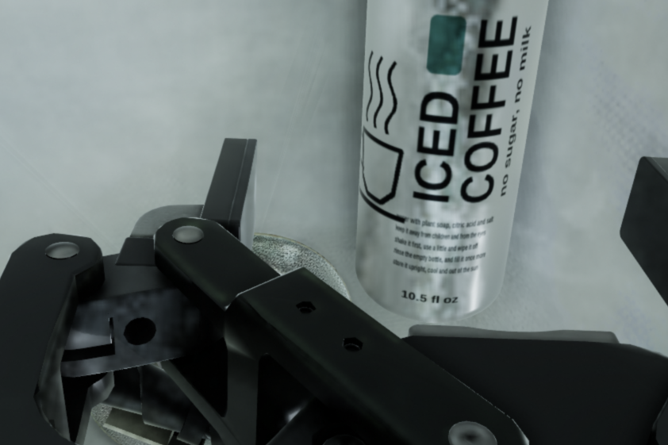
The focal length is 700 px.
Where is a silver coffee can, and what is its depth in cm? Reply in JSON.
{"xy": [492, 1], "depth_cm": 20.0}
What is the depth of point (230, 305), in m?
0.095
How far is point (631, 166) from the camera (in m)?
0.214
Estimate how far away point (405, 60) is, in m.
0.213
